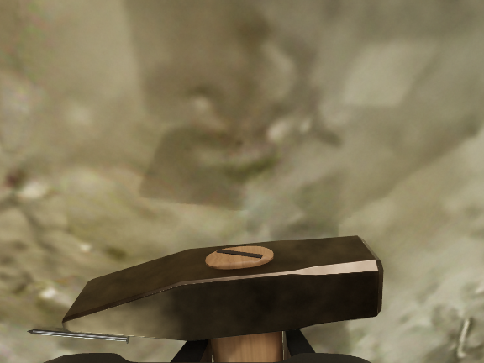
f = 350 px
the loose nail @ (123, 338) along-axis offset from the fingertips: 3 cm
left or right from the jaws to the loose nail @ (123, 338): Left
